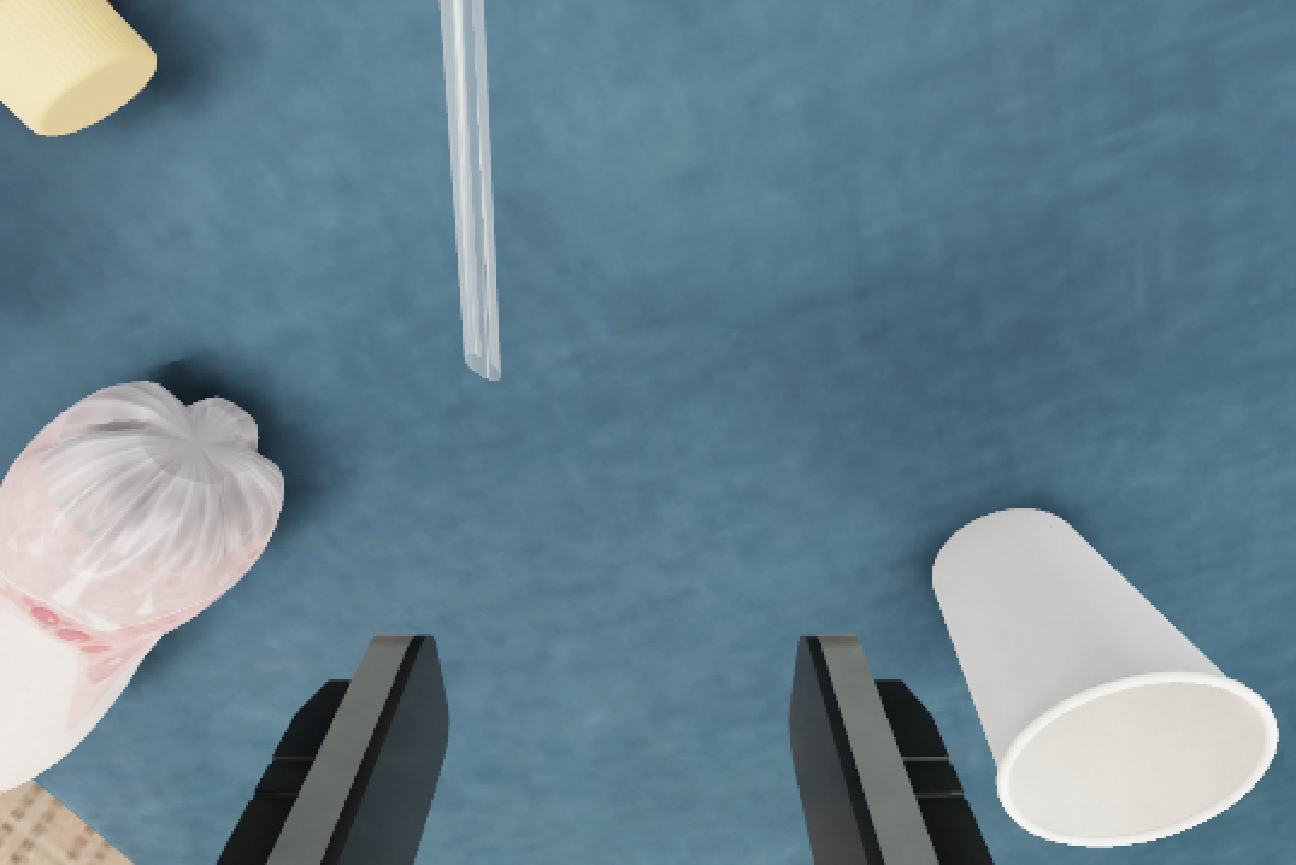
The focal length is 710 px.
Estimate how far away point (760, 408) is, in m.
0.238
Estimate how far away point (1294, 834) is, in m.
0.348
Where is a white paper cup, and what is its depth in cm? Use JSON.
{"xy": [1075, 745], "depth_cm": 23.7}
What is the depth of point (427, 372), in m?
0.232
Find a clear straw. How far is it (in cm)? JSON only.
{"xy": [463, 27], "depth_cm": 17.6}
